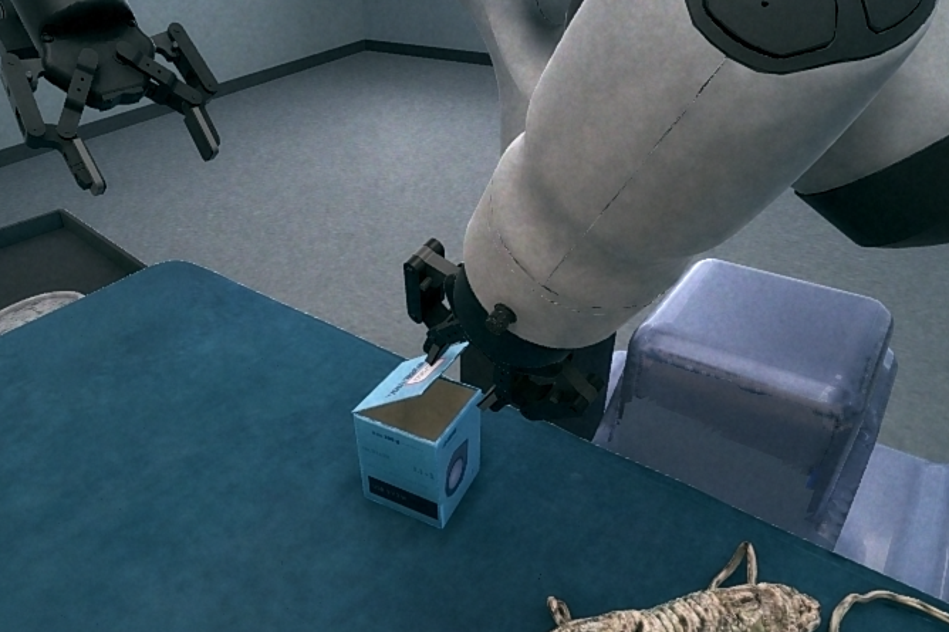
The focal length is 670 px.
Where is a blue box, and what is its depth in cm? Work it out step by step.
Position in the image: (436, 418)
Edge pixels: (410, 360), (435, 526)
Size in pixels = √((435 − 410)² + (526 − 360)²) = 168 px
Actual size ≈ 12.5 cm
Depth = focal length × actual size ÷ size in pixels = 670 × 12.5 ÷ 168 = 49.9 cm
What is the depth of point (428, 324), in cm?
44.1
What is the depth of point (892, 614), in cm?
43.3
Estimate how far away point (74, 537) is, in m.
0.516
